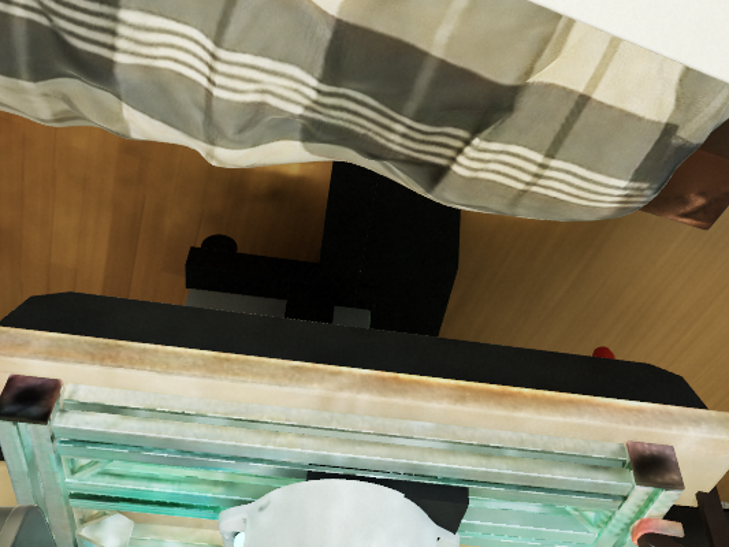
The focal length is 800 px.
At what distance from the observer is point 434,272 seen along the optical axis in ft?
5.005

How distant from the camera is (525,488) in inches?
23.70

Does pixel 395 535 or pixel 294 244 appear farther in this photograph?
pixel 294 244

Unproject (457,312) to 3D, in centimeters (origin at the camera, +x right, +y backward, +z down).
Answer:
(20.7, -177.5, 8.7)

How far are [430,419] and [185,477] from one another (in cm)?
19.8

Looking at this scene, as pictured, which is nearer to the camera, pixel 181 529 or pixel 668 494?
pixel 668 494

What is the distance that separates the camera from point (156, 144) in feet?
4.896

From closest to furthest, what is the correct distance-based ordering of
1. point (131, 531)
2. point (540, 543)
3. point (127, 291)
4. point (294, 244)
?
1. point (540, 543)
2. point (131, 531)
3. point (294, 244)
4. point (127, 291)

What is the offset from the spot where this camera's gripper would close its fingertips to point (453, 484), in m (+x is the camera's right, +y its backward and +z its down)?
(0.062, -0.488, 0.131)

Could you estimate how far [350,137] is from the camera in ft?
2.128

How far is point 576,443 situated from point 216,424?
273 millimetres

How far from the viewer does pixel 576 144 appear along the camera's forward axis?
24.79 inches

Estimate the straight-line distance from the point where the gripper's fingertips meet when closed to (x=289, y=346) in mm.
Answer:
512

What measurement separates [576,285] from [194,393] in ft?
4.095

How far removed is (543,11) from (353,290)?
103.7cm

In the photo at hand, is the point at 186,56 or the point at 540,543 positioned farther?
the point at 540,543

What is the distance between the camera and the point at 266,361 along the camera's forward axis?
600mm

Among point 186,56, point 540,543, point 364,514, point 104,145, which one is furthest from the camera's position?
point 104,145

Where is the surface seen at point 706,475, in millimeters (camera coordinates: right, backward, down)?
(279, -643, 164)

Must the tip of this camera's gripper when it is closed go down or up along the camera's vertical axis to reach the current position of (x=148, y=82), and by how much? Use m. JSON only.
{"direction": "up", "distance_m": 0.175}

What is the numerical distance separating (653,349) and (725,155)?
3.463 ft

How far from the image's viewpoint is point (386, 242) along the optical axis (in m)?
1.477

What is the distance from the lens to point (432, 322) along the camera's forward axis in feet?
5.322

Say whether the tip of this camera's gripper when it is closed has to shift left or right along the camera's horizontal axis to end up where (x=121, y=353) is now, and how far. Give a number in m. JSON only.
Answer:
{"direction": "left", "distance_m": 0.182}

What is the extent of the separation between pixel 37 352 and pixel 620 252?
1297 mm

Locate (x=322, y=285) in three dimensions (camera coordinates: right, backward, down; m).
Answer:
(-0.081, -1.540, 0.022)

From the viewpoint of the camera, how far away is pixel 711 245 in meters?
1.600
